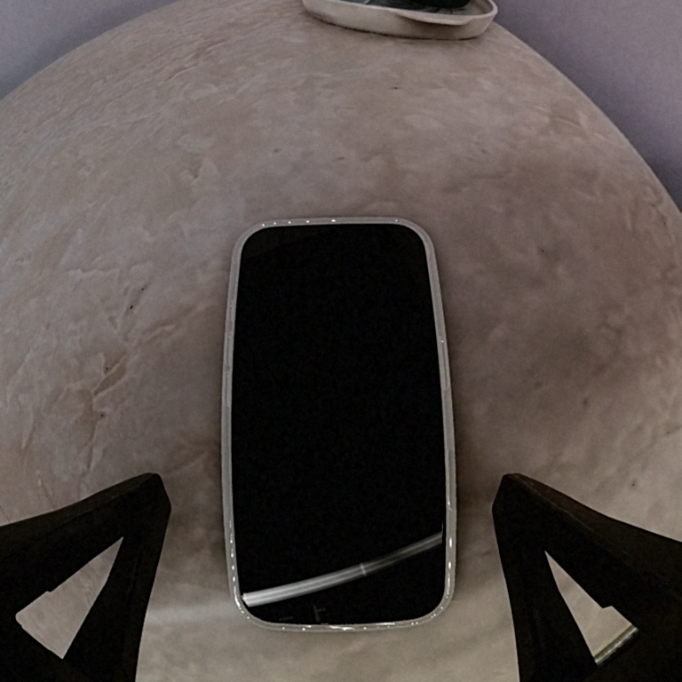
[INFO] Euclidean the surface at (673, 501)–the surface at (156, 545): 22.7 centimetres
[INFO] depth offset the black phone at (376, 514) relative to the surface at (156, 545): 2.5 centimetres
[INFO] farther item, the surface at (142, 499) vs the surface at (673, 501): The surface at (673, 501)
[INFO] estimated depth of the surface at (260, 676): 8.8 centimetres
